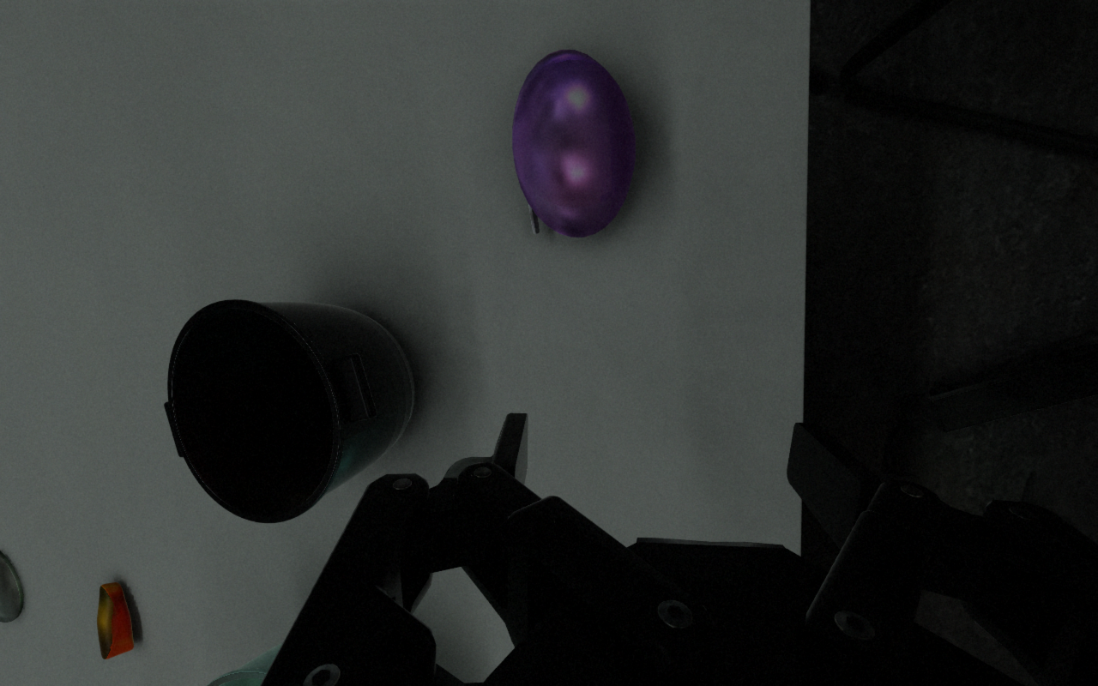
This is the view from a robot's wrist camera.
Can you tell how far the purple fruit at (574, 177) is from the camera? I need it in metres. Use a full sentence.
Along the camera's viewing axis, the purple fruit at (574, 177) is 0.205 m out.
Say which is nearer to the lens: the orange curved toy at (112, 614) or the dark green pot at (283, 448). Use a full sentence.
Measured from the camera, the closer of the orange curved toy at (112, 614) and the dark green pot at (283, 448) is the dark green pot.
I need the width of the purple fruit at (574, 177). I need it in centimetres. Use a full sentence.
To fit around the purple fruit at (574, 177), the fingers should spread 5.7 cm.
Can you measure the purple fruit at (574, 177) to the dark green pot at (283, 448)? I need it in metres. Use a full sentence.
The Euclidean distance from the purple fruit at (574, 177) to the dark green pot at (283, 448) measures 0.255 m.
